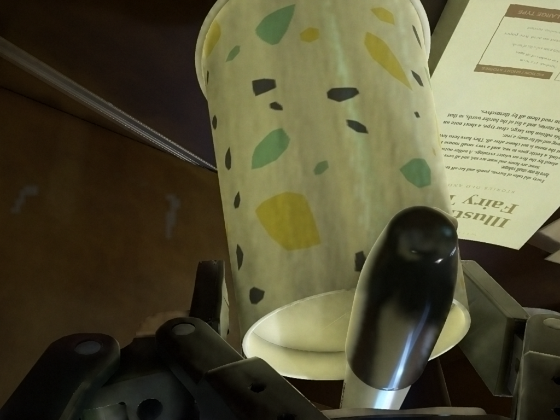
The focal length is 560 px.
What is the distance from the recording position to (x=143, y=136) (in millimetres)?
334

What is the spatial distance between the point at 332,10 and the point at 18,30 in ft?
0.61

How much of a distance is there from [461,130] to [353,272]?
22.7 cm

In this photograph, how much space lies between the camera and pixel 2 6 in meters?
0.27

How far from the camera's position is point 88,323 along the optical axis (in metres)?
0.25

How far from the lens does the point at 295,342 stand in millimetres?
165

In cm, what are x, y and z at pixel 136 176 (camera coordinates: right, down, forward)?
(-8.2, -1.9, 31.9)

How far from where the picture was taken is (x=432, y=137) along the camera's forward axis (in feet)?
0.52

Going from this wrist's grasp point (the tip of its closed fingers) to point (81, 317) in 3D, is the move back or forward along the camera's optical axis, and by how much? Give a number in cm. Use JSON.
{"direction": "forward", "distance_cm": 8.0}

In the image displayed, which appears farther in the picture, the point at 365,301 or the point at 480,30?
the point at 480,30

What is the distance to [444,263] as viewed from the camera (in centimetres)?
8.5

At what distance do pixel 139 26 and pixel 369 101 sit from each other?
0.17m

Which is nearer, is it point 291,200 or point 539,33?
point 291,200

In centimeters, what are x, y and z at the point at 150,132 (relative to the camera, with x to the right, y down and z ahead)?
(-7.8, -4.7, 33.4)

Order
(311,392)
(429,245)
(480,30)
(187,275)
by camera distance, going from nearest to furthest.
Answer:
(429,245)
(480,30)
(187,275)
(311,392)

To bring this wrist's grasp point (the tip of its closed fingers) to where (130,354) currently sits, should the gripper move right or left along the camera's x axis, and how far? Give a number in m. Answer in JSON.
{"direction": "left", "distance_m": 0.048}

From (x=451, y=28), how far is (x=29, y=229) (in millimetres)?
223

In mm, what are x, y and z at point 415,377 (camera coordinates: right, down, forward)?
(29, 36, 120)

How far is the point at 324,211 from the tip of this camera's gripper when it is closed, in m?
0.05

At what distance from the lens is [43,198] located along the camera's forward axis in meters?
0.28

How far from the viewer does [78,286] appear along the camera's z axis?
0.26m

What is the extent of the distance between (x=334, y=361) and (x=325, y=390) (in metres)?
0.30

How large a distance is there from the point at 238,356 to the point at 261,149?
61 millimetres

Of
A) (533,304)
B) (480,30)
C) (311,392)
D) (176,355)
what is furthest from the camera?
(533,304)

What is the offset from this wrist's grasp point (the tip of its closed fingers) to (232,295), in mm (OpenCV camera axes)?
(-44, 25, 141)

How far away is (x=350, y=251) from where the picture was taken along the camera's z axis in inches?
4.95

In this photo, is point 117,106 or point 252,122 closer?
point 252,122
